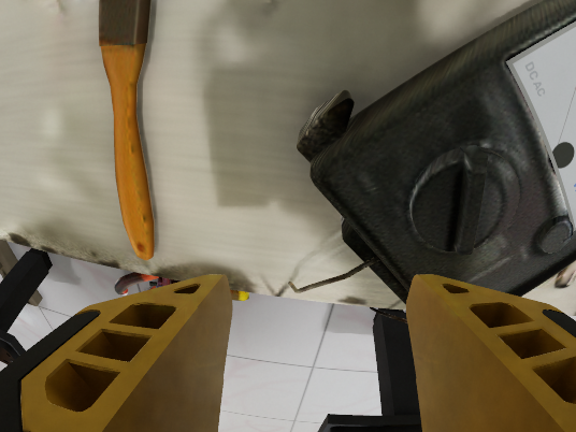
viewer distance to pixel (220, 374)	2.9 in.
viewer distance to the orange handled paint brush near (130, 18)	4.1 in.
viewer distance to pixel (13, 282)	15.4 in.
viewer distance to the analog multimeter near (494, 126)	3.6 in.
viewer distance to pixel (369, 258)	5.4 in.
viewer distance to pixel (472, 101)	3.5 in.
